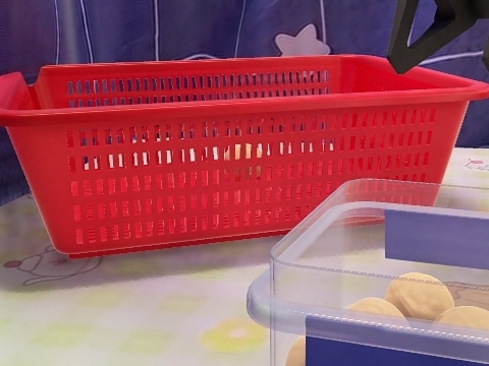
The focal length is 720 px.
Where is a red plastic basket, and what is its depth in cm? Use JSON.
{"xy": [155, 205], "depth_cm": 47.4}
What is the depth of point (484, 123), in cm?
80.6
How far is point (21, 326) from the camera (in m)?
0.387
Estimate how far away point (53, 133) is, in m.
0.430
